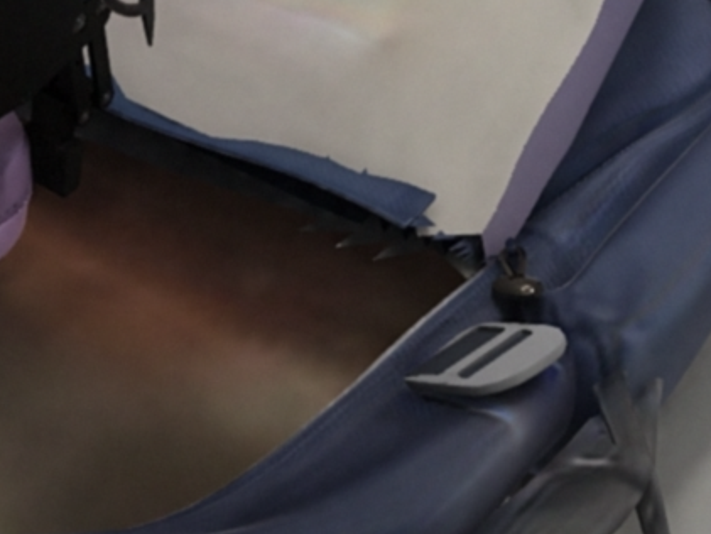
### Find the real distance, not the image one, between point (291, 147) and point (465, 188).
0.056 m

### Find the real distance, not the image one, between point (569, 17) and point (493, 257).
0.085 m

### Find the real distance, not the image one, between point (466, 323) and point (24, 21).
0.145 m

